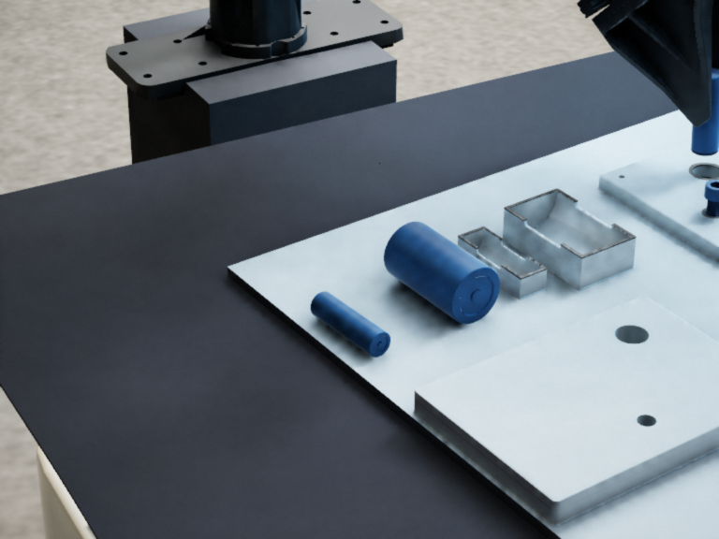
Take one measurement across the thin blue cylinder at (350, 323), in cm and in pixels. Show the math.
True span ≈ 1.4 cm
Edge pixels: (342, 335), (358, 312)
Span in pixels = √((358 − 342)² + (335 − 312)²) = 28 px
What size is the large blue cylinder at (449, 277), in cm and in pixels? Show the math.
True span ≈ 6.6 cm
Edge pixels: (390, 238), (492, 306)
Span in pixels = √((492 − 390)² + (306 − 238)²) = 123 px
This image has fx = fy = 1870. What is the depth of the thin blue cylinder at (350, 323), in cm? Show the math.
Depth = focal length × true span ÷ span in pixels = 1870 × 1.4 ÷ 28 = 93.5 cm
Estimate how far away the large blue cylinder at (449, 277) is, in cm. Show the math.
Depth = focal length × true span ÷ span in pixels = 1870 × 6.6 ÷ 123 = 100.3 cm
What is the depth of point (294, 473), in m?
0.874
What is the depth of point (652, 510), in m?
0.842
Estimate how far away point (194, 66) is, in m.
1.245
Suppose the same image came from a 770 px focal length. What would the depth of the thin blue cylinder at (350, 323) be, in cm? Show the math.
Depth = focal length × true span ÷ span in pixels = 770 × 1.4 ÷ 28 = 38.5 cm
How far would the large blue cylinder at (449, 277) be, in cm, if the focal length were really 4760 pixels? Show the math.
Depth = focal length × true span ÷ span in pixels = 4760 × 6.6 ÷ 123 = 255.4 cm
